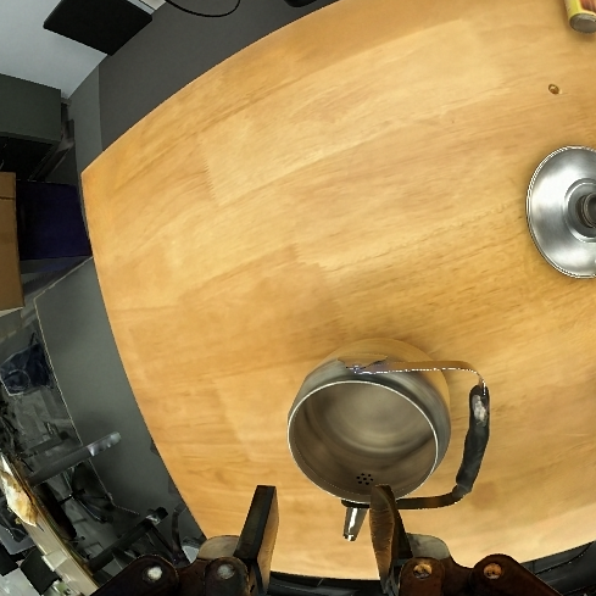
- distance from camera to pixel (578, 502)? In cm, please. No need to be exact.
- about 20 centimeters
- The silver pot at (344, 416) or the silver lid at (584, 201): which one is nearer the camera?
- the silver lid
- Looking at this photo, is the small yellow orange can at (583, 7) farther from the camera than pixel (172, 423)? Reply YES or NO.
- NO
